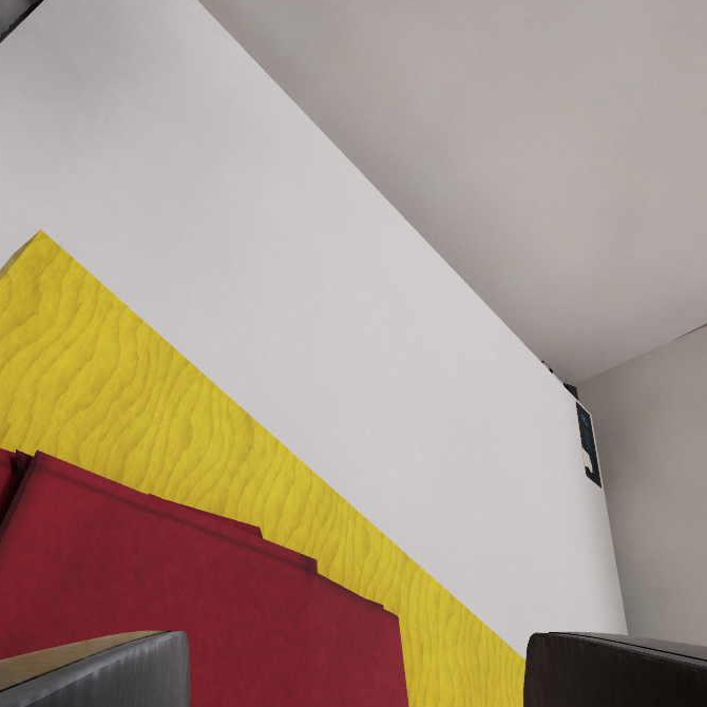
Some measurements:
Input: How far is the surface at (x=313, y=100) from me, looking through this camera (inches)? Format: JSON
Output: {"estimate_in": 32.2}
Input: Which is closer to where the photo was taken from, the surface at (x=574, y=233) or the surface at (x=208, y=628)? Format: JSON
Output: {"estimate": "surface at (x=208, y=628)"}
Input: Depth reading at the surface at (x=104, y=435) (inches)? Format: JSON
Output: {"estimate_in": 11.9}
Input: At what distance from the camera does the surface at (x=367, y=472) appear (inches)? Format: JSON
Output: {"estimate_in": 22.9}
